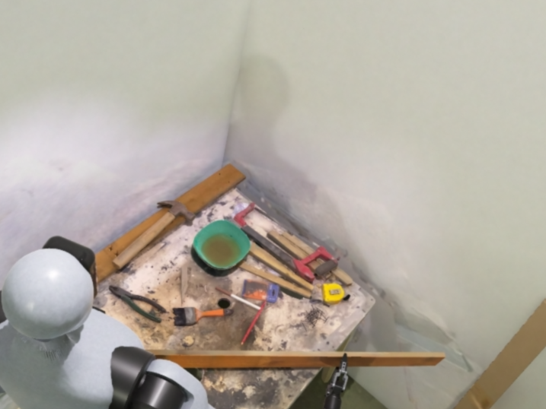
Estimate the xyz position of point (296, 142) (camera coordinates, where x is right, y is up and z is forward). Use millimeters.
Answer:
(75, 197, 2083)

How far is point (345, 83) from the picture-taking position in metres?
1.811

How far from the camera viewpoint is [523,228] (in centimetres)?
167.9

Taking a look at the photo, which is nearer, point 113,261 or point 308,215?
point 113,261

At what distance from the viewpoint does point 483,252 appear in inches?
71.44

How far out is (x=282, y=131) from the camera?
210.1 centimetres

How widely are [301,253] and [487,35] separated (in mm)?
976

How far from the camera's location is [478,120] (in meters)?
1.592

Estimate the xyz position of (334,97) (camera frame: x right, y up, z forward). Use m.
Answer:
(0.176, 0.304, 1.867)

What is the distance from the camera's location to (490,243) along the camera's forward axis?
1780mm

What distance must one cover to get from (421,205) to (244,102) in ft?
2.225

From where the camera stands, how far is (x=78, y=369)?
1.186 m

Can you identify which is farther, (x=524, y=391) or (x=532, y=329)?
(x=524, y=391)

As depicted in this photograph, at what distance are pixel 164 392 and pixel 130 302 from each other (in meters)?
0.762

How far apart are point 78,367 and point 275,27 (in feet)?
3.654

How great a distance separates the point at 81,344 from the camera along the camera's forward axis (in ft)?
3.993

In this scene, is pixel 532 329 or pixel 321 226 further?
pixel 321 226
